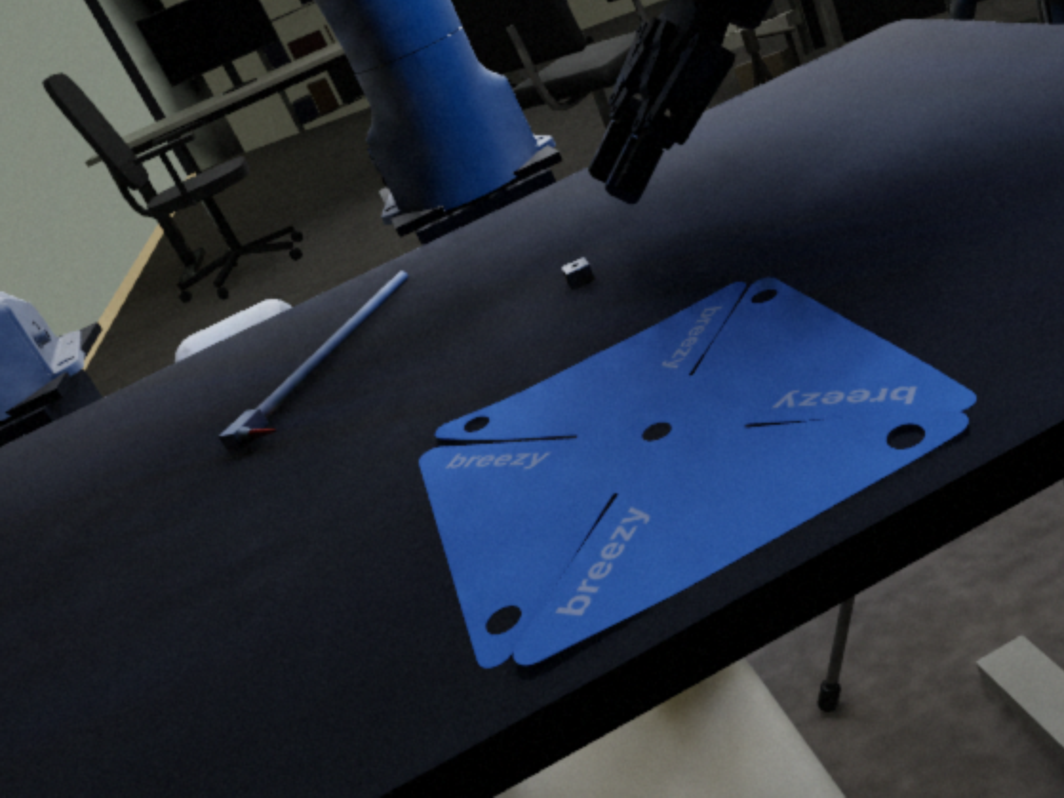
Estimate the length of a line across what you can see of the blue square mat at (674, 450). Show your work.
Physical size: about 21.0 cm
Edges: (449, 564), (892, 342)
Apparent size = sqrt((892 - 449)^2 + (564 - 342)^2) = 496 px
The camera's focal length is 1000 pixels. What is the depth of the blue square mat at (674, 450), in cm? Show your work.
Distance = focal length * physical size / apparent size = 1000 * 21.0 / 496 = 42.3 cm
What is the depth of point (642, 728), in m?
1.13
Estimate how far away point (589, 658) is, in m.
0.33
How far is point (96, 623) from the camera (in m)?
0.49
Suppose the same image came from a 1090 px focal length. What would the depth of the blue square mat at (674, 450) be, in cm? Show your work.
Distance = focal length * physical size / apparent size = 1090 * 21.0 / 496 = 46.1 cm
